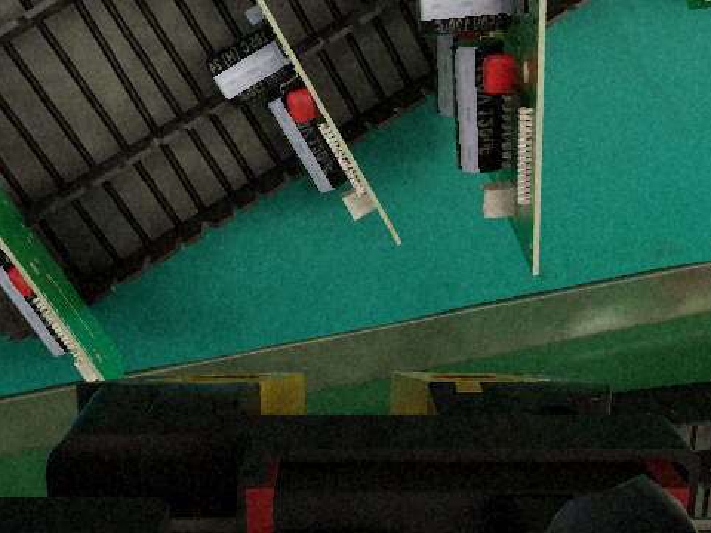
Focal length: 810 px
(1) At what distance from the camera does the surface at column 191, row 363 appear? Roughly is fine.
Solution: Approx. 37 cm
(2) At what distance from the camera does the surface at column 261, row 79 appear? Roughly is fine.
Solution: Approx. 28 cm
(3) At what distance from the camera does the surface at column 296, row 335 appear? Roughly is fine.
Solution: Approx. 38 cm
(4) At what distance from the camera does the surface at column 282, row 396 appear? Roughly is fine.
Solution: Approx. 14 cm
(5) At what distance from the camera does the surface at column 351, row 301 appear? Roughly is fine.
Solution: Approx. 38 cm
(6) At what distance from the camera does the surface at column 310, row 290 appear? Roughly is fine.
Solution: Approx. 37 cm
